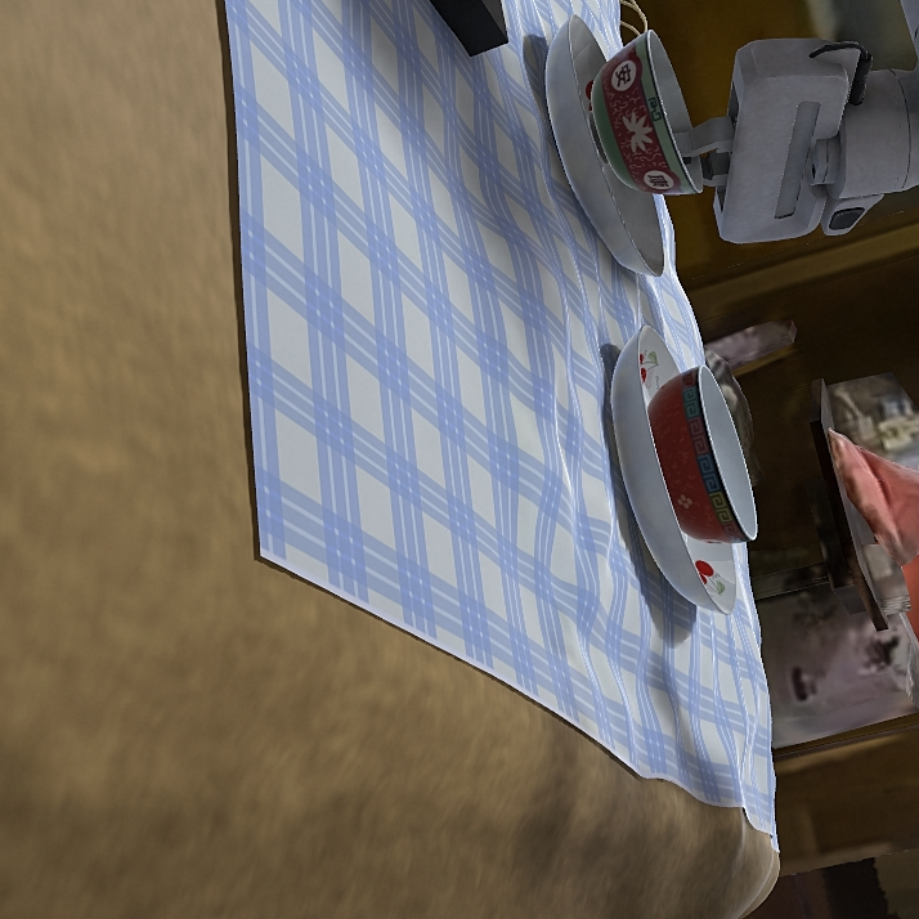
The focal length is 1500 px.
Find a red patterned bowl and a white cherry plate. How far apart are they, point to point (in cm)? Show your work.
Red patterned bowl: pixel (631, 148), depth ≈ 100.3 cm
White cherry plate: pixel (707, 564), depth ≈ 99.7 cm
Gap in the image plane ≈ 28.2 cm
Depth gap = 100.3 − 99.7 = 0.6 cm
Straight-line distance = √(gap in the image plane² + depth gap²) = √(28.2² + 0.6²) = 28.2 cm
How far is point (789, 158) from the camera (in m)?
1.080
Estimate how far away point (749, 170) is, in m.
1.081
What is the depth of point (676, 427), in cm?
89.9
